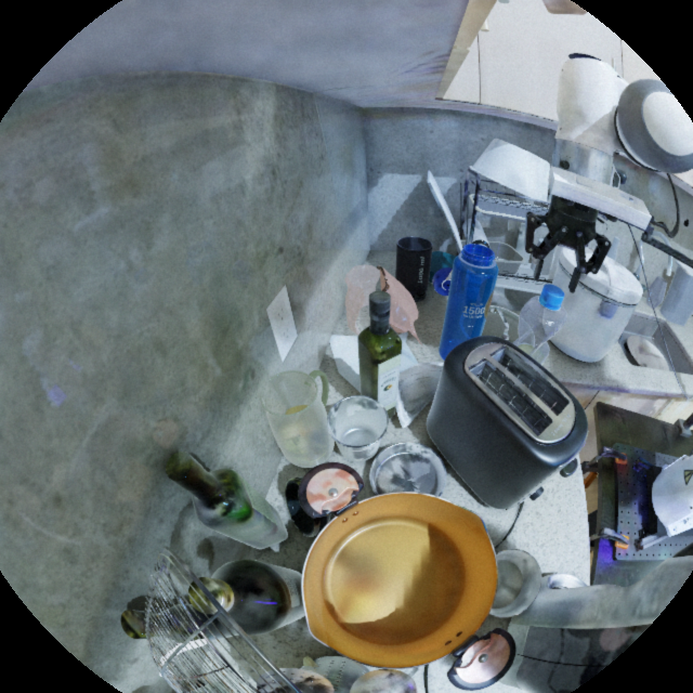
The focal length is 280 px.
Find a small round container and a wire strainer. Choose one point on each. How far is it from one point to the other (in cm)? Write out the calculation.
Small round container: at (363, 439), depth ~ 51.7 cm
Wire strainer: at (265, 657), depth ~ 6.1 cm
Gap in the image plane ~ 8.1 cm
Depth gap = 51.7 - 6.1 = 45.6 cm
Straight-line distance = sqrt(gap in the image plane**2 + depth gap**2) = sqrt(8.1**2 + 45.6**2) = 46.3 cm
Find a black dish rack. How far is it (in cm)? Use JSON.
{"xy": [486, 207], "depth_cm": 77.1}
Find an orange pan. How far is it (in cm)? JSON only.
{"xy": [421, 580], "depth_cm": 31.4}
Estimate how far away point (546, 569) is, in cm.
28.2
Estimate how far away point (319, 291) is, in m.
0.610
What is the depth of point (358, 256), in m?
0.947
